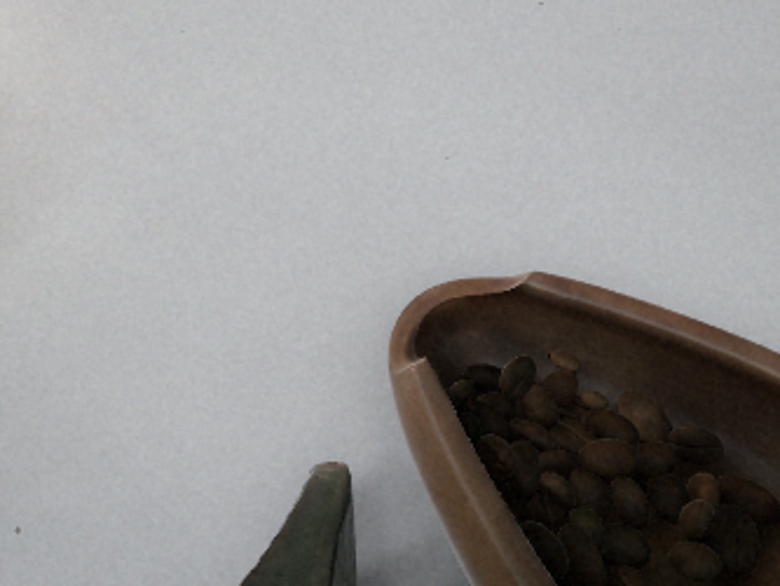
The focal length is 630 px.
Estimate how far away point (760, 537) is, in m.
0.116
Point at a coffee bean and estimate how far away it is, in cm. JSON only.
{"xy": [645, 420], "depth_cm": 12.7}
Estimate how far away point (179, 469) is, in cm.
13.9
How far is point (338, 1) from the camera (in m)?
0.301
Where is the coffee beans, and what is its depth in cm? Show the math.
Position in the image: (739, 547)
Edge pixels: (732, 573), (753, 480)
Size in the image = √((753 − 732)² + (573 − 480)²) = 95 px
Real size ≈ 1.7 cm
Distance from the camera = focal length × real size ÷ size in the image = 630 × 1.7 ÷ 95 = 11.3 cm
